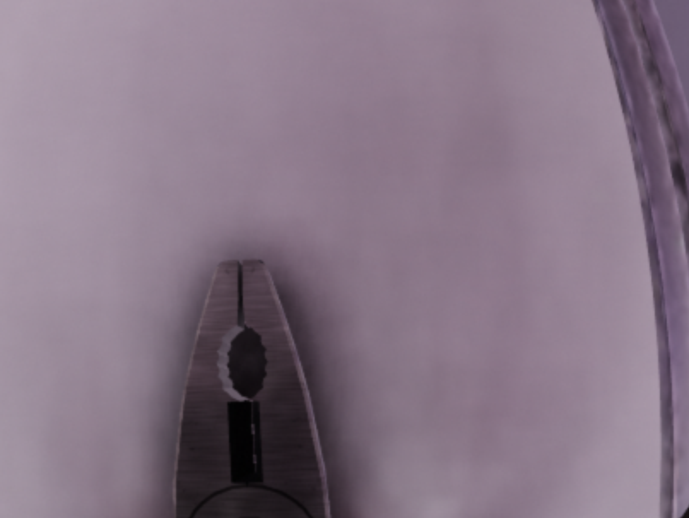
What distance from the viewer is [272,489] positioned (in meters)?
0.10

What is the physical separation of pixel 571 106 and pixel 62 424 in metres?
0.15

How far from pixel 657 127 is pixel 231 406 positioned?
14.5 cm

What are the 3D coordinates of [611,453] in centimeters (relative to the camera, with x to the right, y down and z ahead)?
(6.4, 4.5, 11.6)

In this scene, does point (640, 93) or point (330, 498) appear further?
point (640, 93)

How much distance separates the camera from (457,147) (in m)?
0.13

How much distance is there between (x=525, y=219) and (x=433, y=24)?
5.8cm

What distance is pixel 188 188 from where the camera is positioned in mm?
127

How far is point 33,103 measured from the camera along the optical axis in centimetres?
13.2

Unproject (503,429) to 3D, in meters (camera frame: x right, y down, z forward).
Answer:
(0.036, 0.038, 0.117)

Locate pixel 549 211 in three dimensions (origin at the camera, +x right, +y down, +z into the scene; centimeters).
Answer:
(5.0, -1.2, 12.9)

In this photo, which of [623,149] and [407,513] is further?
[623,149]

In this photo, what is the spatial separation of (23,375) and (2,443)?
0.060 feet

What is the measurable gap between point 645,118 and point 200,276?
5.36 inches

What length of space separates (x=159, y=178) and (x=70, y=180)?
0.079 feet

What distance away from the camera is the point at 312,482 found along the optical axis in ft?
0.32

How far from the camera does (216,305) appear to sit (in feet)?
0.34

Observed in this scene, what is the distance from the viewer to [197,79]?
0.439 ft

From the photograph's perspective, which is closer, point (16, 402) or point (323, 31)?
point (16, 402)

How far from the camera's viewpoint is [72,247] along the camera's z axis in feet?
0.40

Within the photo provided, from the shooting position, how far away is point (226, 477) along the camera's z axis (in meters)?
0.10
